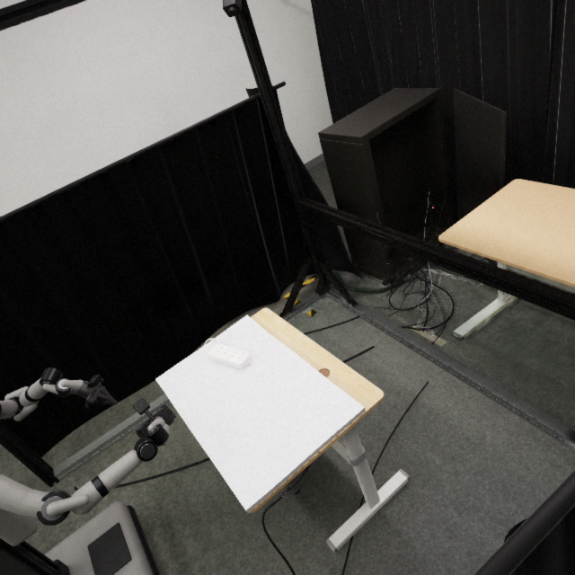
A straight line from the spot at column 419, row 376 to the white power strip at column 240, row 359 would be 3.4 ft long.
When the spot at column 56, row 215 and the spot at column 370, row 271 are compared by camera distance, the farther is the spot at column 370, row 271.
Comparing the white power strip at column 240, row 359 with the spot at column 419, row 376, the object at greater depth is the spot at column 419, row 376.
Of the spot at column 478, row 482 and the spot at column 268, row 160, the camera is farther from the spot at column 268, row 160.
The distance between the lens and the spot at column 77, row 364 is 8.5 ft.
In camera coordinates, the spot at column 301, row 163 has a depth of 9.0 ft.
